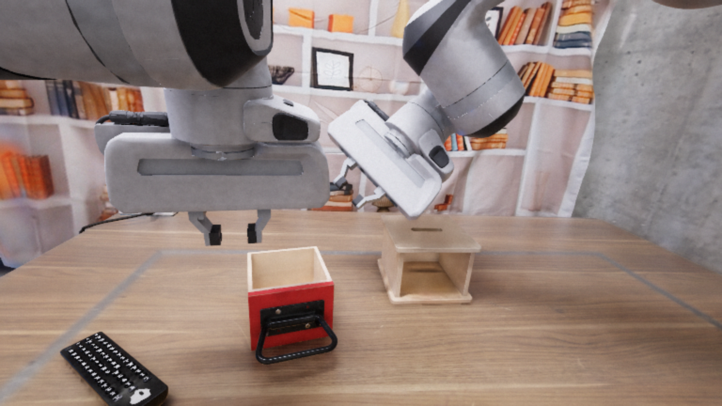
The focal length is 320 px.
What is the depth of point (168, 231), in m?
0.770
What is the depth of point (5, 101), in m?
0.740
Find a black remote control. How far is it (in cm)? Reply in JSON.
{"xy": [98, 372], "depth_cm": 36.5}
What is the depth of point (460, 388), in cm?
39.8
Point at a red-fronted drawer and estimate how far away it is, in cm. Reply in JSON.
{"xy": [284, 299], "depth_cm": 42.5}
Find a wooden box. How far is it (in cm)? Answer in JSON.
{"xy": [425, 267], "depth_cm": 66.2}
